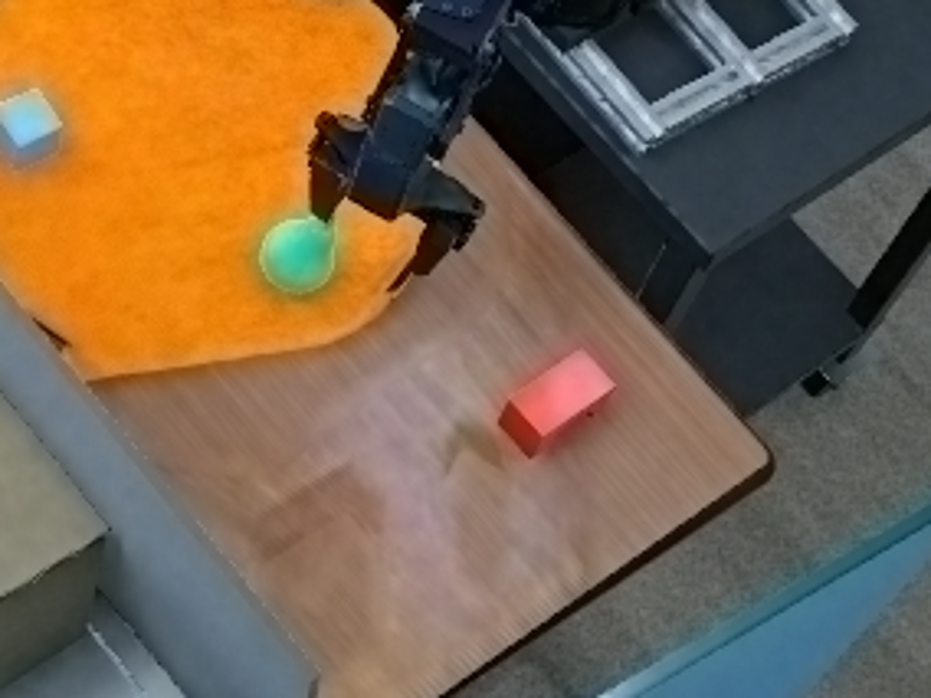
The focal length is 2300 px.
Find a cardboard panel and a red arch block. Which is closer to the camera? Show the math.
Cardboard panel: at (175, 584), depth ≈ 112.9 cm
Red arch block: at (542, 421), depth ≈ 126.1 cm
Comparison: 112.9 < 126.1
Closer to the camera: cardboard panel
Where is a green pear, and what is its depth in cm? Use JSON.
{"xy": [296, 247], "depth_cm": 126.7}
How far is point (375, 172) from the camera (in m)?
1.149
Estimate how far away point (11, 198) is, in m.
1.286
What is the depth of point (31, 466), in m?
1.184
